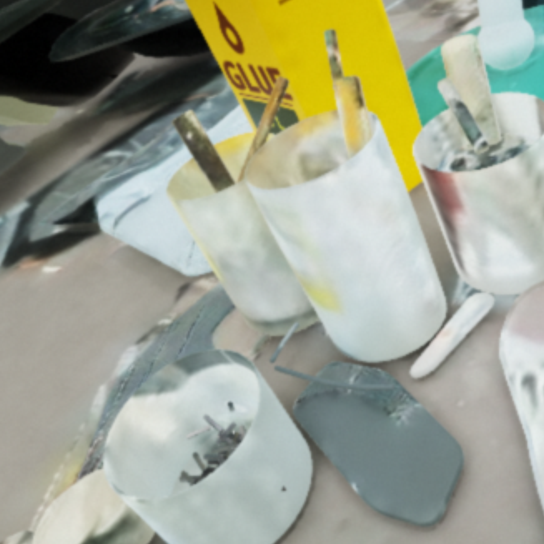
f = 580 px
need width of the white beaker located at <240, 459>

103 mm.

Depth check: which is nearer the camera, the white beaker located at <240, 459> or the tall white beaker located at <378, 250>?

The white beaker.

